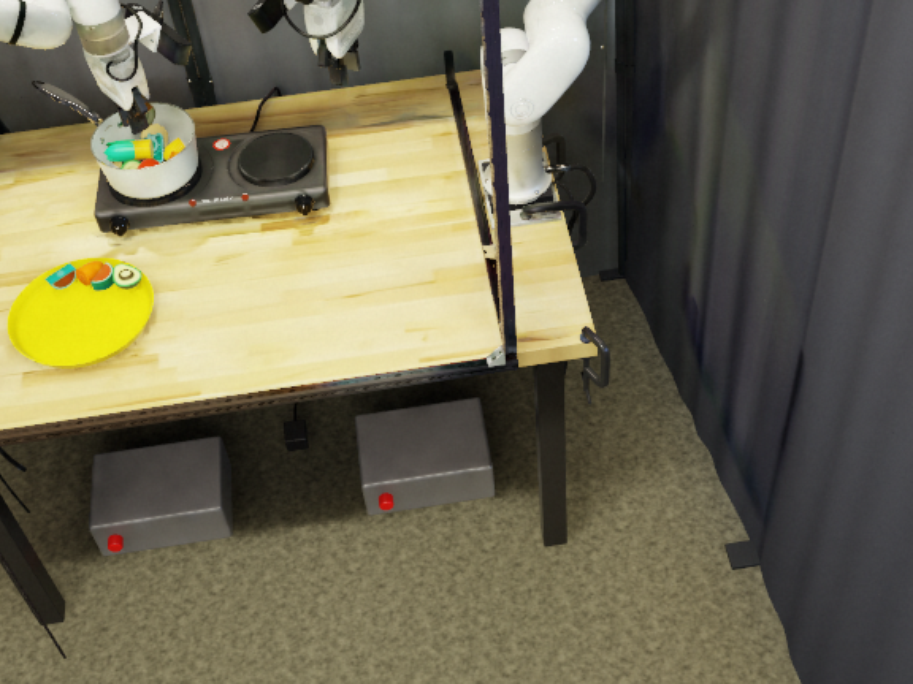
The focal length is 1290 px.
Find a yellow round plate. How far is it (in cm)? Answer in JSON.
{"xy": [121, 314], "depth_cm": 223.1}
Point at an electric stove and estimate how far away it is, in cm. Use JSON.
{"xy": [262, 165], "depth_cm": 235.6}
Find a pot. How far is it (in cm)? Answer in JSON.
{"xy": [164, 178], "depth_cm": 227.5}
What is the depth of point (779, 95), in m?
2.026
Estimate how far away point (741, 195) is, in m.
2.314
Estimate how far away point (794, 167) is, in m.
2.037
